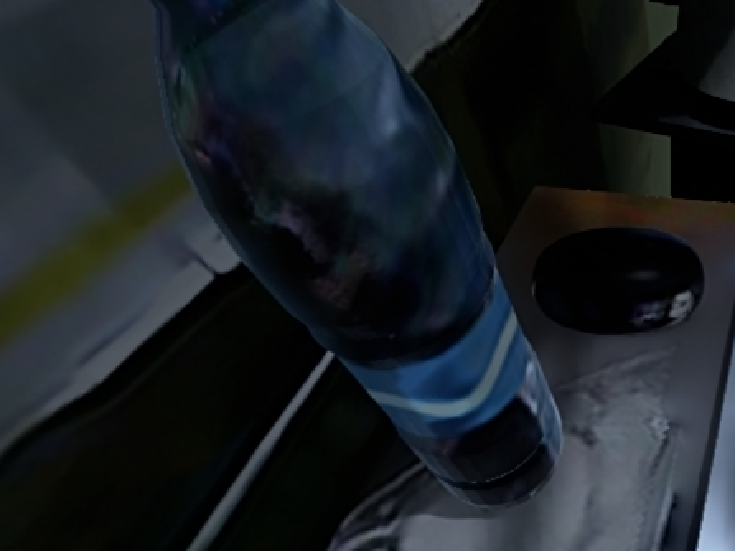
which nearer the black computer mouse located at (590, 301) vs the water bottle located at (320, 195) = the water bottle
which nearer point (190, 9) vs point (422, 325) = point (190, 9)
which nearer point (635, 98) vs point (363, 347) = point (363, 347)
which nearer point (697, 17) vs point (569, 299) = point (569, 299)
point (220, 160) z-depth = 11 cm
